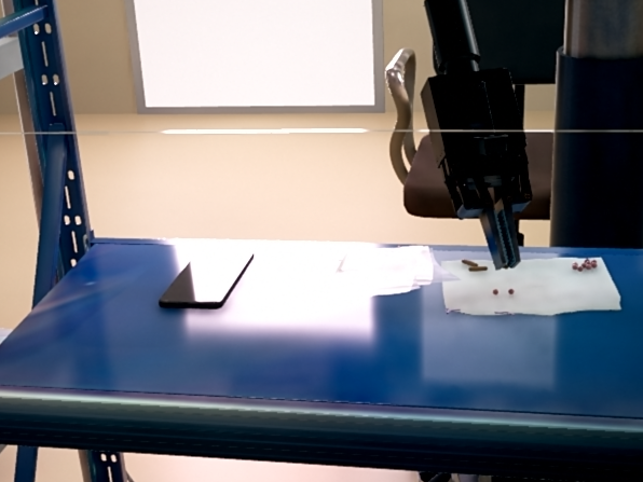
> How far off is the black phone at pixel column 204, row 275 from whoever took this picture (cm)? Round it.
124 cm
> How much more distant from the viewpoint is point column 261, row 255 than point column 308, row 349 (cm)? Round it.
24 cm
> Point column 610, row 298 or point column 545, row 57, which one's closer?
point column 610, row 298
> what depth is point column 597, row 107 at
Give it in cm. Round it.
168 cm
> Work out how far the black phone at pixel column 204, row 275 is from point column 627, row 238. Give it in cm. Round it.
80 cm
> distance from camera to point column 572, row 244 (cm)? Round it.
178 cm
> What's the range from the camera to point column 627, row 238 (cm)? Round it.
175 cm
